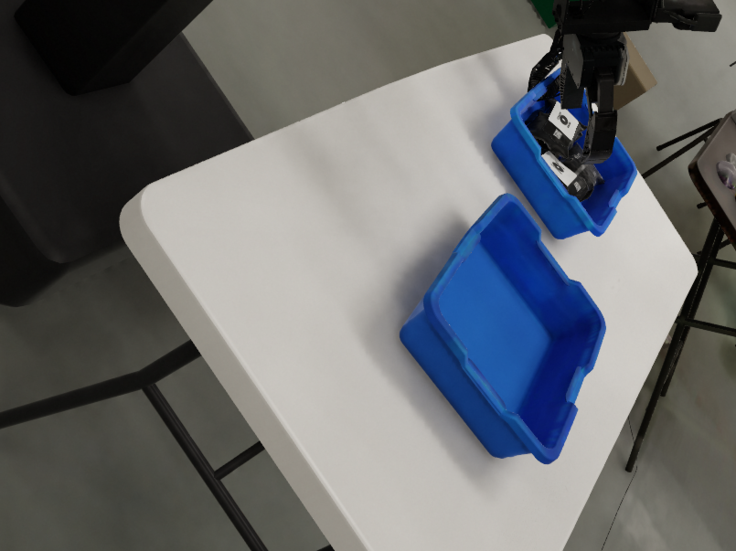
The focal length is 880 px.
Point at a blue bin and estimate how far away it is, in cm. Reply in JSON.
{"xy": [485, 326], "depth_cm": 112.9}
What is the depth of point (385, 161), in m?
1.136
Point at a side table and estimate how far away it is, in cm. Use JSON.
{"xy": [718, 204], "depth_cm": 224.7}
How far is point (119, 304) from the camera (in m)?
1.640
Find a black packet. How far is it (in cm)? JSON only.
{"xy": [557, 139], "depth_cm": 146.6}
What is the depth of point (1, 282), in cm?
132.4
